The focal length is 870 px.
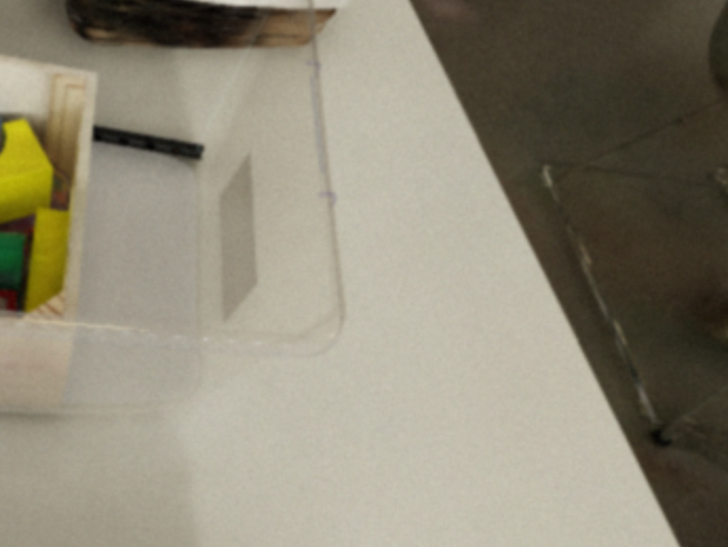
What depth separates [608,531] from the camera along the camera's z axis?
1.396ft

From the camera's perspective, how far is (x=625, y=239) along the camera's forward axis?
5.578 ft

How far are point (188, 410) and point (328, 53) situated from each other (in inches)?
10.38

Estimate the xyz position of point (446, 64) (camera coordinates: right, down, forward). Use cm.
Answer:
(16.9, -42.9, 180.0)

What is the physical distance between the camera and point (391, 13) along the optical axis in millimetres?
592

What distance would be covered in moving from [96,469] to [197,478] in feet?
0.14

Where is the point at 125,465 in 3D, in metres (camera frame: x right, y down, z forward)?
(-0.099, 0.080, 0.357)

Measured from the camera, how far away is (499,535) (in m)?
0.40

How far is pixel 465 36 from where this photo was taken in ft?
6.16

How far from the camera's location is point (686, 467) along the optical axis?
1438 mm

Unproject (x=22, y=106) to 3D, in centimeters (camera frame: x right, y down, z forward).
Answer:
(-15.2, -7.4, 38.5)

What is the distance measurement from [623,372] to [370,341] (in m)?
1.17

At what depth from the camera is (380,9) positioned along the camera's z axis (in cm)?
59.1

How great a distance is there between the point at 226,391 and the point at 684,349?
136.4 cm

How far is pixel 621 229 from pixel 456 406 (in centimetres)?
136.7

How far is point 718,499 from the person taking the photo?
4.675ft

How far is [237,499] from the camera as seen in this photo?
0.37 meters

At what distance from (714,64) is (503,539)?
1.13 metres
